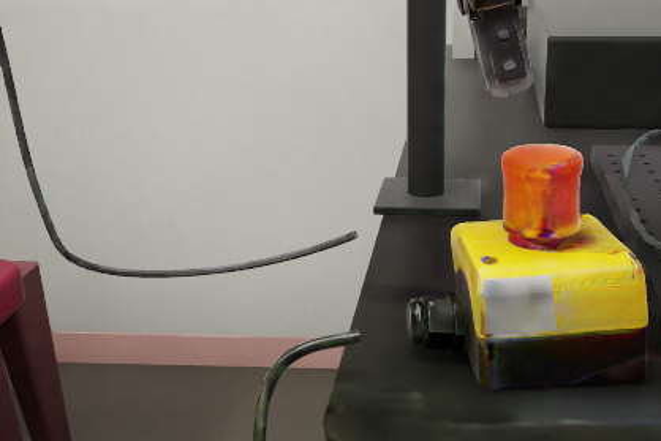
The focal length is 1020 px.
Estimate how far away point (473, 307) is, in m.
0.456
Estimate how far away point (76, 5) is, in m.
2.141
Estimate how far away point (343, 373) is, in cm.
48.2
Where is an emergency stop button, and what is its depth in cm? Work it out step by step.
Location: (549, 320)
Opposite edges: (517, 145), (531, 387)
Apparent size = √((531 - 517)² + (387 - 145)²) = 242 px
True size ≈ 11.0 cm
Depth = focal length · true size / apparent size = 1020 · 11.0 / 242 = 46.4 cm
